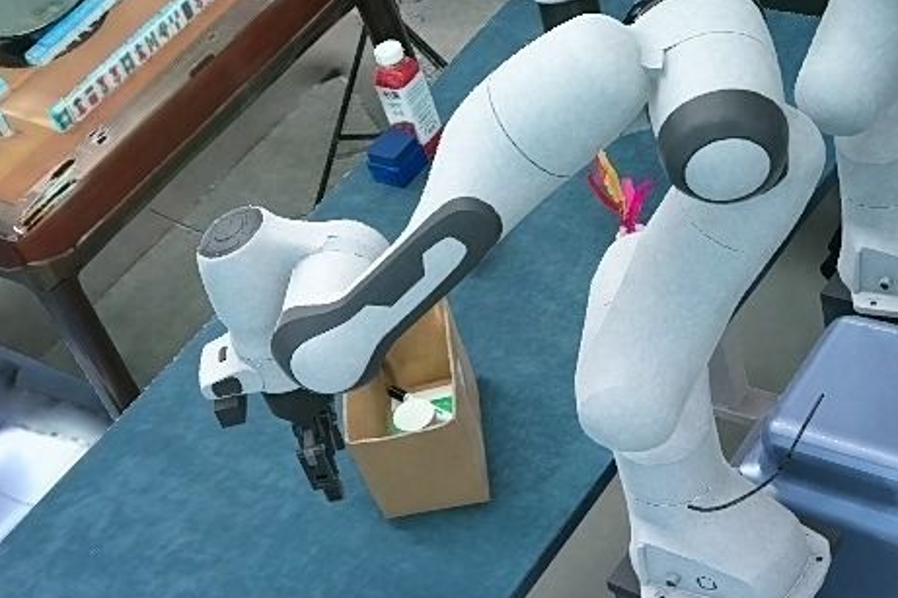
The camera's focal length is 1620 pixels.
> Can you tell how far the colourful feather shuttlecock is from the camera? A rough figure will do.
2.2 metres
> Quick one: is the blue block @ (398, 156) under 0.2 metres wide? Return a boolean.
true
